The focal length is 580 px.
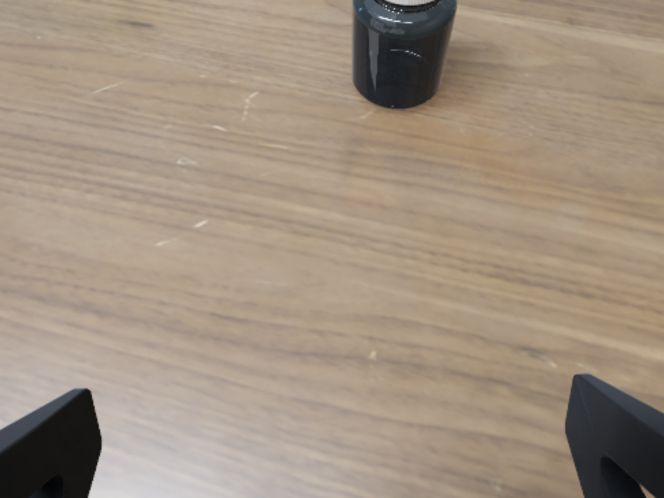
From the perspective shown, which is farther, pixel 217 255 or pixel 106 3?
pixel 106 3

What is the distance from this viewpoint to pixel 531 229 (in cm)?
25.3

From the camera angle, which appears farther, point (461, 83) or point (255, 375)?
point (461, 83)

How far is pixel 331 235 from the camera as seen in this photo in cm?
25.4

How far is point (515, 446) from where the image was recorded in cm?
21.3

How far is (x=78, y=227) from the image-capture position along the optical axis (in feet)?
0.847

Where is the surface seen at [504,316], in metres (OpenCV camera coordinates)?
(0.070, 0.027, 0.235)

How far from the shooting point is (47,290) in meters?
0.245

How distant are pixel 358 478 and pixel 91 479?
11.8 centimetres

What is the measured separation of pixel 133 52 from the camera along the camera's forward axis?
0.306 meters

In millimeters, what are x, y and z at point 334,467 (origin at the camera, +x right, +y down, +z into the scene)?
(1, 77, 212)

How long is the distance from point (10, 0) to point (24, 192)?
0.134m

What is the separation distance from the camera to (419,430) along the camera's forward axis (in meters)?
0.216

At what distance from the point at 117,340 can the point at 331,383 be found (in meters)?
0.085

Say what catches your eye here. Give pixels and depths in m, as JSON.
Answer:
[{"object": "medicine bottle", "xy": [408, 72], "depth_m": 0.258}]

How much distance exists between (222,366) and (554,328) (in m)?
0.132

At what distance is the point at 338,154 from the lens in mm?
273
